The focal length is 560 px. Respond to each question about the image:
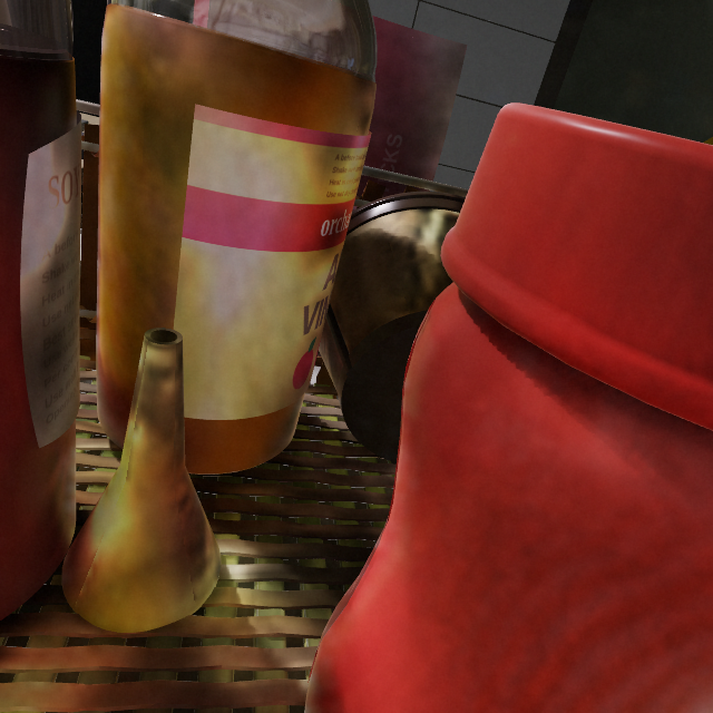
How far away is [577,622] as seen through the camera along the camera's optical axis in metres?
0.060

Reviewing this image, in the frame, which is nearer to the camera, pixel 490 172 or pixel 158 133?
pixel 490 172

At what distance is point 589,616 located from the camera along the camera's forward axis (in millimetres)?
59

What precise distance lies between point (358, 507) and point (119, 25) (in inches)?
5.71

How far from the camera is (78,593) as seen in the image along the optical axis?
12.6 centimetres

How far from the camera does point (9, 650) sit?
0.116 m

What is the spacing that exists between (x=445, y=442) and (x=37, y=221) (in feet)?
0.239

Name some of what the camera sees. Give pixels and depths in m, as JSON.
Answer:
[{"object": "yellowish container", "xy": [156, 520], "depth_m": 0.123}]

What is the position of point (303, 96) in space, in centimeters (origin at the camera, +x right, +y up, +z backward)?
(-1.2, 5.7, -12.3)

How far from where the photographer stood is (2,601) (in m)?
0.116

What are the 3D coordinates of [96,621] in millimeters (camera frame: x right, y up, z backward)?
(-58, -59, -124)

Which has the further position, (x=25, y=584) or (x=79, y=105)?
(x=79, y=105)

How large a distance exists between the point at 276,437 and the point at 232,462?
0.016 m

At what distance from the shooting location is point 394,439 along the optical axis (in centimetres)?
18.9

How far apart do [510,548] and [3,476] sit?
0.092 metres

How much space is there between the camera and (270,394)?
162mm

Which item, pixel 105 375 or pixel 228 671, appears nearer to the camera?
pixel 228 671

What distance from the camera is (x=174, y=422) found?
0.385 feet
